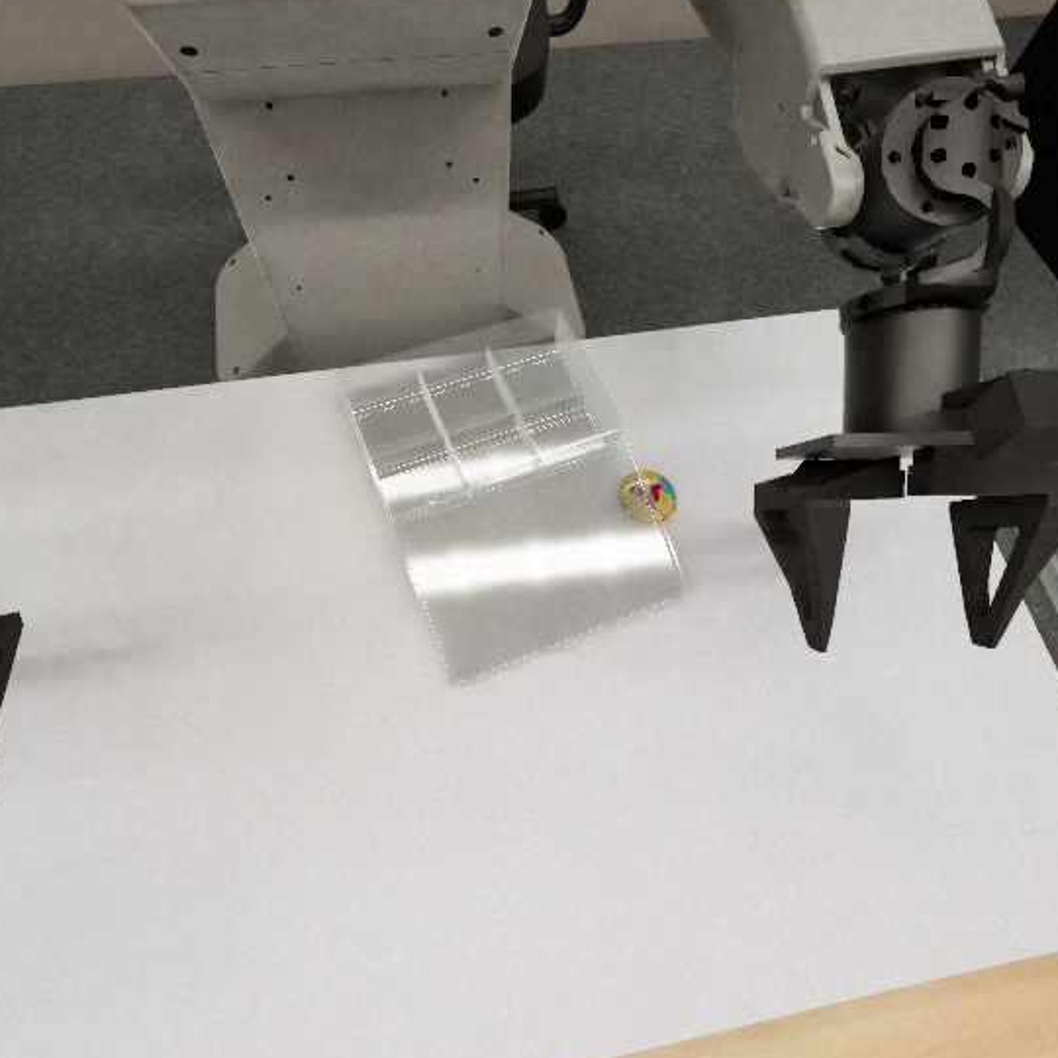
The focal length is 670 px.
<question>Camera-to-clear divided box @ [520, 541] range?</question>
<answer>Roughly 462mm.</answer>
<question>Would a 90mm slot accommodate the clear divided box @ [520, 541] widthwise? Answer yes or no.</question>
<answer>No.</answer>
